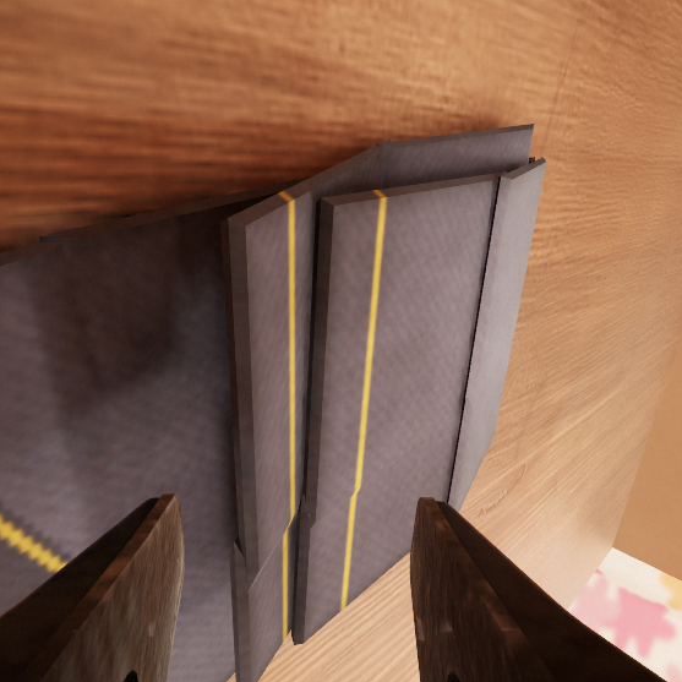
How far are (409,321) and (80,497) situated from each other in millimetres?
78

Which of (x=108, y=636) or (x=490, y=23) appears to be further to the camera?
(x=490, y=23)

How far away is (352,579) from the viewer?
15.7 centimetres

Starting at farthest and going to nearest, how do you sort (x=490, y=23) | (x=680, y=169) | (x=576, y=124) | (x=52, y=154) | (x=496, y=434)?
(x=680, y=169) > (x=496, y=434) > (x=576, y=124) > (x=490, y=23) > (x=52, y=154)

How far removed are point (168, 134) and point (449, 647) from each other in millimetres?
97

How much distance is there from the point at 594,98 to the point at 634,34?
4.1cm

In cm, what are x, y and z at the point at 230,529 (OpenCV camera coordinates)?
(-2.7, 4.7, 15.0)

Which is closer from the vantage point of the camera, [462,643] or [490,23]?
[462,643]

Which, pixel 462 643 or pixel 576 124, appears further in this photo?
pixel 576 124

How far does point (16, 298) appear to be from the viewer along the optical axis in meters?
0.093

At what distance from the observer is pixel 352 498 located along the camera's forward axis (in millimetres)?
144

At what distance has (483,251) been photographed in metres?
0.164

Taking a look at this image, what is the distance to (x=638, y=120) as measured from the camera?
12.33 inches

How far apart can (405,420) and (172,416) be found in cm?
6.0

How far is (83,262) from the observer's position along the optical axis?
0.099m

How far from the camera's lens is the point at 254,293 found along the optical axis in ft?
0.303

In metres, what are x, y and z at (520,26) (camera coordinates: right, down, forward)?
(0.058, -0.101, 0.198)

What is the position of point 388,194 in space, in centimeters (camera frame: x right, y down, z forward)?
(0.9, -2.9, 12.1)

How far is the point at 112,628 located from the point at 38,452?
0.168ft

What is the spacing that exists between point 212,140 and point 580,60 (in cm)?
18.1

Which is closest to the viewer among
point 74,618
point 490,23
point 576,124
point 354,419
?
point 74,618

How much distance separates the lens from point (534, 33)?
206 millimetres

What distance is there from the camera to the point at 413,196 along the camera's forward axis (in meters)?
0.127
